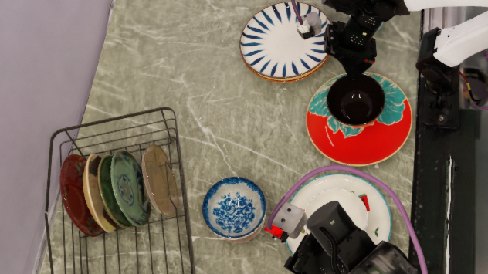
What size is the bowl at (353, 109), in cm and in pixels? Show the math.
Physical span ≈ 11.6 cm
Opposite edges: (326, 101), (385, 101)
Apparent span = 385 − 326 = 59 px
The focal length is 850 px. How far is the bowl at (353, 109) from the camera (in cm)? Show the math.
Depth = focal length × physical span / apparent span = 850 × 11.6 / 59 = 167.1 cm
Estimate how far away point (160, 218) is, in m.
1.683
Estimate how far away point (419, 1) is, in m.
1.474
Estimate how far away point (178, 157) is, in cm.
168.8
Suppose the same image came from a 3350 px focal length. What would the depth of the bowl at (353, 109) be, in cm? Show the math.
Depth = focal length × physical span / apparent span = 3350 × 11.6 / 59 = 658.6 cm
